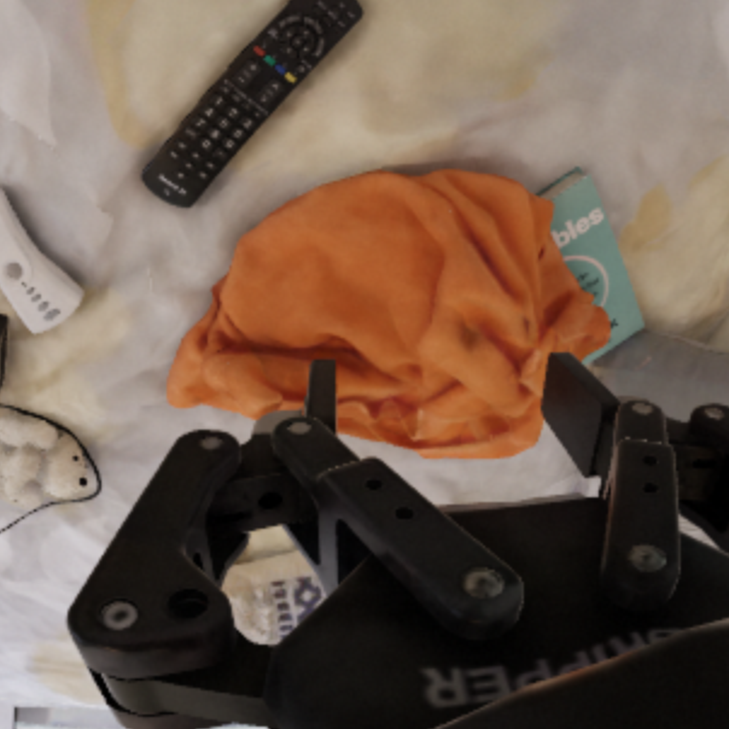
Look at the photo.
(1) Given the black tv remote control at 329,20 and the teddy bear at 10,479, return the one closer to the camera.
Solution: the black tv remote control
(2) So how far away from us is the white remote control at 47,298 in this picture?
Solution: approximately 41.2 cm
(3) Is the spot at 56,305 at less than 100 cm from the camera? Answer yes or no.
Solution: yes
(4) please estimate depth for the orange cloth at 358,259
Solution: approximately 40.8 cm
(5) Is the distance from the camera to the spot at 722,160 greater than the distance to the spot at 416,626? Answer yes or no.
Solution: yes
